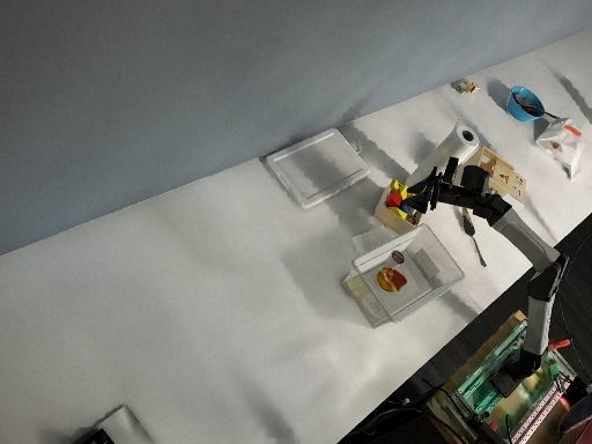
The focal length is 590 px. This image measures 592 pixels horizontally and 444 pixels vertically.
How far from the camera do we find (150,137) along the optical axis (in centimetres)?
125.7

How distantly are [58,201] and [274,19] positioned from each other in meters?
0.590

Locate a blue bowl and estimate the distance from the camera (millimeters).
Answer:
(525, 116), 2454 millimeters

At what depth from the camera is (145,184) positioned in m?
1.430

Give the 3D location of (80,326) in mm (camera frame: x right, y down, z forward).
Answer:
(-467, 226, 1269)

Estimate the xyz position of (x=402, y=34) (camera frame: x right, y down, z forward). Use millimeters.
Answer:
(304, -533, 1664)

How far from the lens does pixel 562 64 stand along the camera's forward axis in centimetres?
299.3

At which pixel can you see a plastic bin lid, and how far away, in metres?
[339, 163], 1.875 metres

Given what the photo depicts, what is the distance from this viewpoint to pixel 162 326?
134.8cm

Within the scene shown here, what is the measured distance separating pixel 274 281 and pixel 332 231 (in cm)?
27.4

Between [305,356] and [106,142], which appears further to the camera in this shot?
[305,356]

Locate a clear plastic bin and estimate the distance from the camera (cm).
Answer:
(439, 275), 174.4 cm

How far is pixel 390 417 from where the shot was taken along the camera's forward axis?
89.48 inches

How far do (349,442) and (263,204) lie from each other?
52.34 inches

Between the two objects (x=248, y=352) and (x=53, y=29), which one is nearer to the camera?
(x=53, y=29)

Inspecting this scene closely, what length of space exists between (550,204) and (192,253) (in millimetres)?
1493

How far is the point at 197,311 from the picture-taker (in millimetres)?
1404

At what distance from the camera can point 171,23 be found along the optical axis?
98.6cm

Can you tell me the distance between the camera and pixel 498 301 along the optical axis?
135.26 inches

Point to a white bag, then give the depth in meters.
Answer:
(563,143), 2.437 meters
